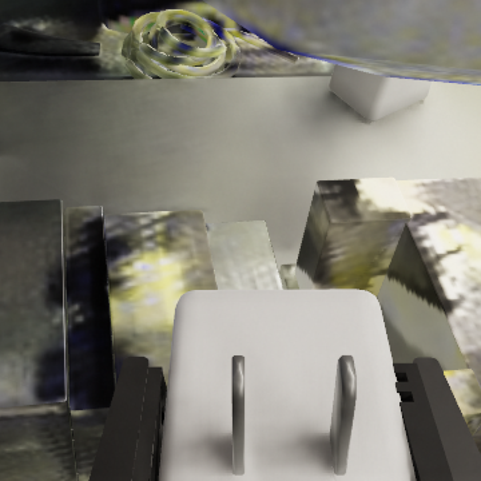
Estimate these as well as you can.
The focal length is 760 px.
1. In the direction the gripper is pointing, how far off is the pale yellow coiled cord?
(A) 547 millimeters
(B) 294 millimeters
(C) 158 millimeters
B
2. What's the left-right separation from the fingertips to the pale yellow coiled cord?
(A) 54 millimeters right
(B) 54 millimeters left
B
